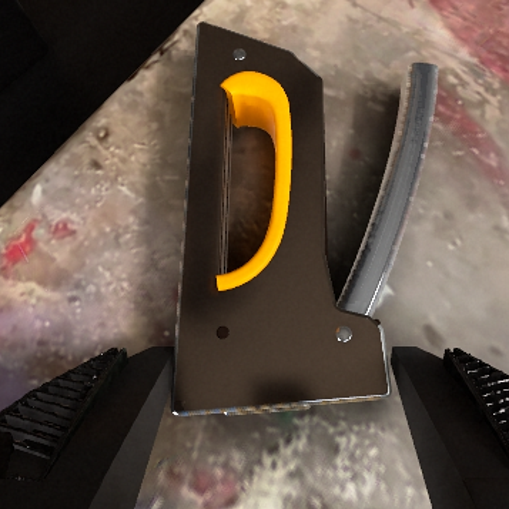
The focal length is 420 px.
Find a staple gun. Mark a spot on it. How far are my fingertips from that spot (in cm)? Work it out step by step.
Where the fingertips would meet: at (284, 324), depth ≈ 17.9 cm
Staple gun: at (270, 307), depth ≈ 15.4 cm
Ahead = object depth - fingertip depth = 15.4 - 17.9 = -2.5 cm
Right of the fingertips ≈ -0.5 cm
Down from the fingertips ≈ -0.9 cm
Straight-line distance = sqrt(ahead^2 + right^2 + down^2) = sqrt((-2.5)^2 + (-0.5)^2 + (-0.9)^2) = 2.7 cm
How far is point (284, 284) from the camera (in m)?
0.157
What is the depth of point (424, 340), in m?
0.175
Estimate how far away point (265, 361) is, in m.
0.149
